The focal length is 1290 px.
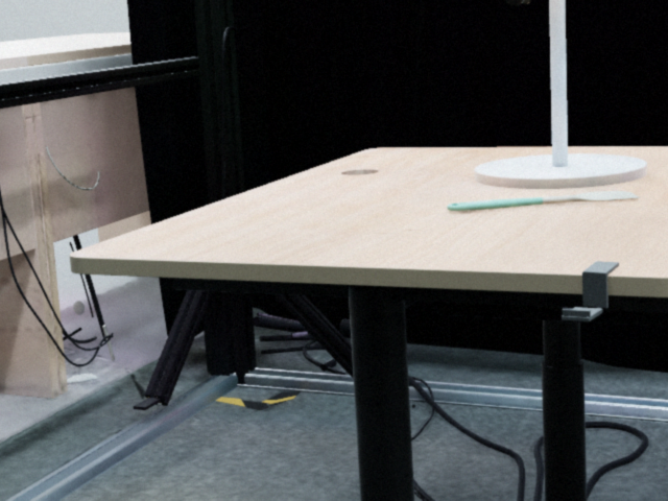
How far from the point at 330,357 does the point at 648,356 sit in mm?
726

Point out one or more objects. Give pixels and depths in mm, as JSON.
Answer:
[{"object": "white hook stand", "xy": [546, 169], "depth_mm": 1548}, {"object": "teal spatula", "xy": [511, 203], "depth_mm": 1364}]

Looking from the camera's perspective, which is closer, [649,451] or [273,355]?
[649,451]

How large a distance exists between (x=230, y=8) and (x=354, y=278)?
1663mm

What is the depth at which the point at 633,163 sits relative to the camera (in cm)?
156.8

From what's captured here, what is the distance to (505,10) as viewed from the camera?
8.965 feet

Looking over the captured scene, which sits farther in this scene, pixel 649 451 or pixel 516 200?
pixel 649 451

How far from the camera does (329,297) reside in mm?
3032

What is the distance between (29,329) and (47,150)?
0.39m

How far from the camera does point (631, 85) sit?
8.797 feet

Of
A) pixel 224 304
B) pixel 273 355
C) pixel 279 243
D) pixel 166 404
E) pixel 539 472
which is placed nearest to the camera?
pixel 279 243

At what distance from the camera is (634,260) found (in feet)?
3.55

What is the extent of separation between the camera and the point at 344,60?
2941mm

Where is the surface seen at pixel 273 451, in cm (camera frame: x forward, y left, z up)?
(241.1, 11.2, -37.5)

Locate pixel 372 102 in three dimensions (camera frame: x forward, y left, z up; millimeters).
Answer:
(2903, -86, 332)

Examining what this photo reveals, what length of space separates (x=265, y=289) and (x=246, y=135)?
1.90 m

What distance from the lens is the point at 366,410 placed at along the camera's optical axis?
1.20 m

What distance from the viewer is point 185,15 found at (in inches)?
111.24
